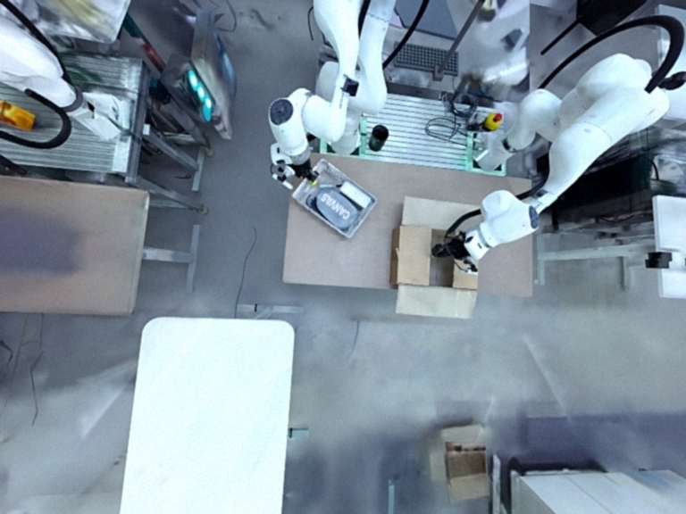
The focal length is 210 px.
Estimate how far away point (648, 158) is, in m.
1.36
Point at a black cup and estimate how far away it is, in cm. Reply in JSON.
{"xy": [380, 135], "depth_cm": 113.5}
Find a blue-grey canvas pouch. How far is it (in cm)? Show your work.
Pixel: (324, 205)
Edge pixels: (317, 195), (355, 223)
Apparent size = sqrt((355 - 317)^2 + (223 - 195)^2) = 47 px
Real size: about 20.4 cm
Distance = focal length * real size / apparent size = 210 * 20.4 / 47 = 91.1 cm
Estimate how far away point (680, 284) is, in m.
1.21
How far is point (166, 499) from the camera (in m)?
0.81
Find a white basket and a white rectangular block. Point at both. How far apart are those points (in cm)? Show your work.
White basket: at (328, 178), depth: about 96.7 cm
White rectangular block: at (345, 190), depth: about 90.7 cm
Offset in the image plane: about 10.4 cm
Depth offset = 96.7 - 90.7 = 6.0 cm
Total distance = sqrt(offset in the image plane^2 + depth offset^2) = sqrt(10.4^2 + 6.0^2) = 12.0 cm
